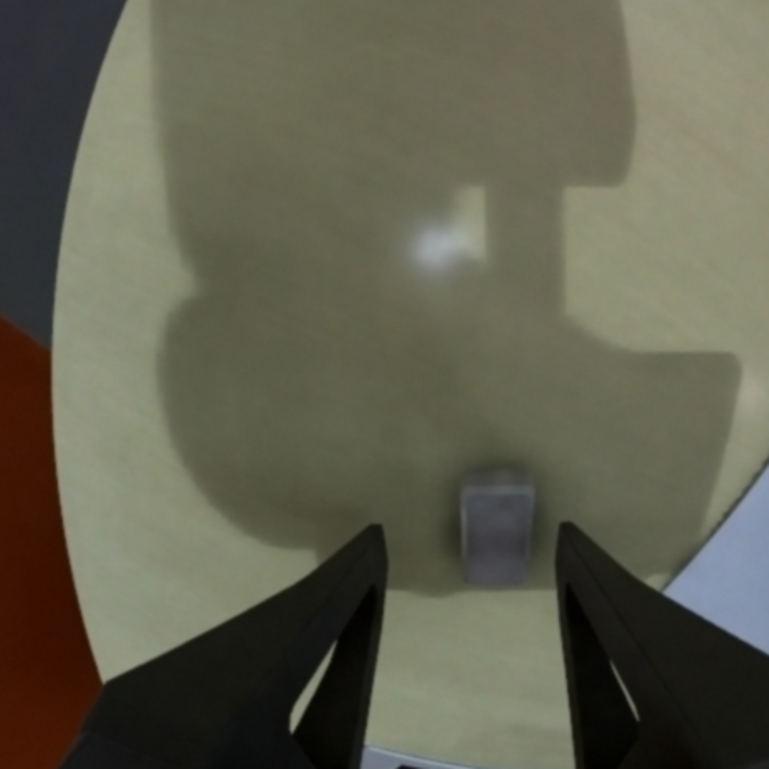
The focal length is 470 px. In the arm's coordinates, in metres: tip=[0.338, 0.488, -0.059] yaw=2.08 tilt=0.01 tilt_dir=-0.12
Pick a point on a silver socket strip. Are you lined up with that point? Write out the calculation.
Silver socket strip: at (405, 766)
Spot straight below the gripper: (471, 519)
Error right in the image ≈ -0.036 m
Error up in the image ≈ -0.181 m
Image right, in the arm's axes = (cos(yaw), sin(yaw)) = (cos(2.08), sin(2.08)) = (-0.487, 0.873)
Image up, in the arm's axes = (-sin(yaw), cos(yaw)) = (-0.873, -0.487)
Move = error right · image right + error up · image up = -0.036 · (-0.487, 0.873) + (-0.181) · (-0.873, -0.487) = (0.176, 0.057) m
New position = tip + move = (0.338, 0.488) + (0.176, 0.057) = (0.514, 0.545) m
Distance to move = √(0.176² + 0.057²) = 0.185 m
Lined up (within 0.02 m)? 0.185 ≥ 0.02, so no
